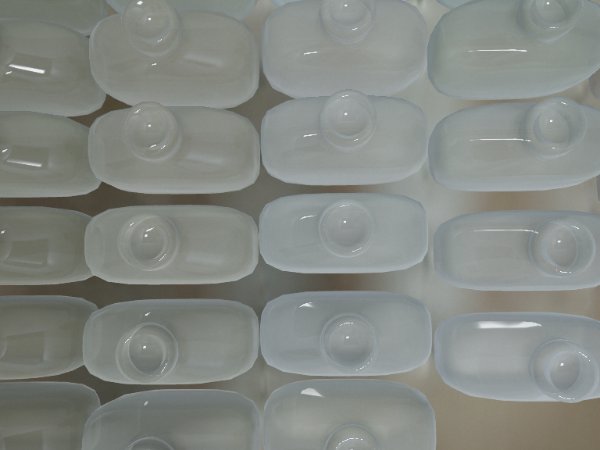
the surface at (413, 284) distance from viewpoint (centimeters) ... 16.1
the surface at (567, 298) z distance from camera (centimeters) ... 15.9
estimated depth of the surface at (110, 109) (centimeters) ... 16.6
